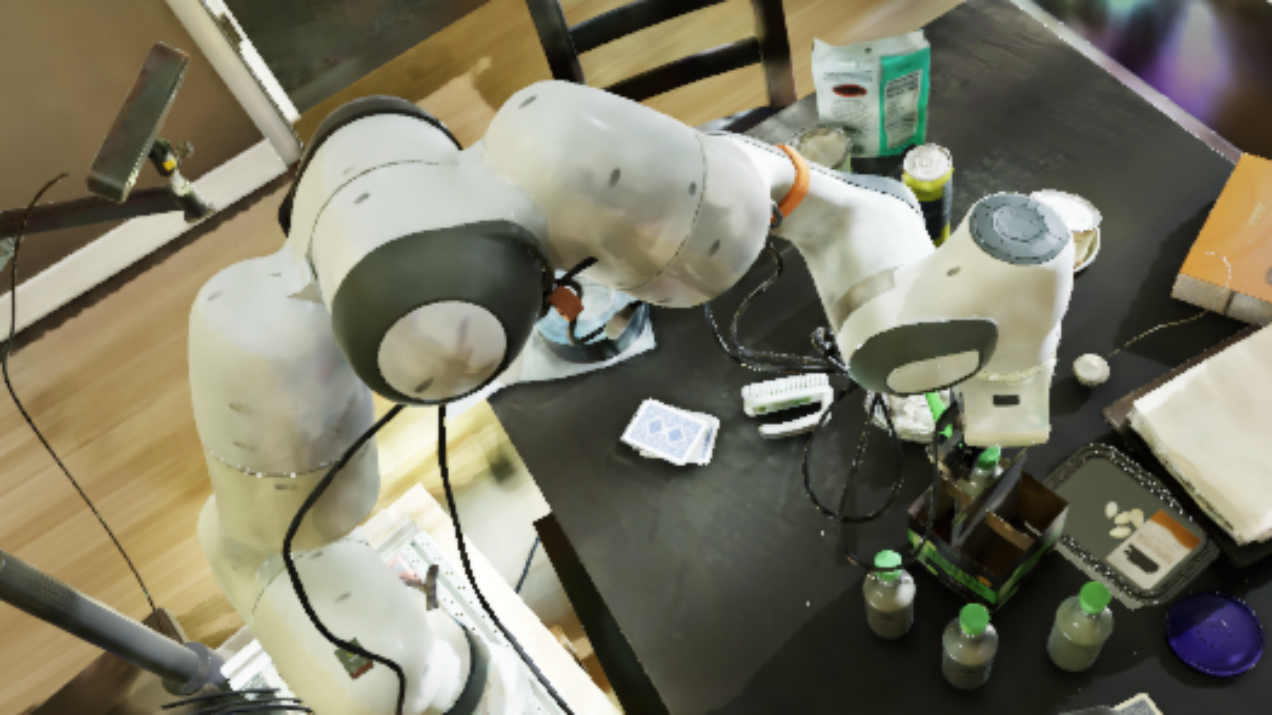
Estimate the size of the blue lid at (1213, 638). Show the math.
Actual size ≈ 9.0 cm
Edges: (1213, 591), (1213, 678)
Apparent size = 678 − 591 = 87 px
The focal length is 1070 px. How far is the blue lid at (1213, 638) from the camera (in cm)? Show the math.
Depth = focal length × actual size / apparent size = 1070 × 9.0 / 87 = 110.7 cm
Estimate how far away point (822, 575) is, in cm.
119.7
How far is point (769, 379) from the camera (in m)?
1.33
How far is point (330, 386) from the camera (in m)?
0.63
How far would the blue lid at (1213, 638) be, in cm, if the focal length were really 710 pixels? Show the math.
Depth = focal length × actual size / apparent size = 710 × 9.0 / 87 = 73.4 cm
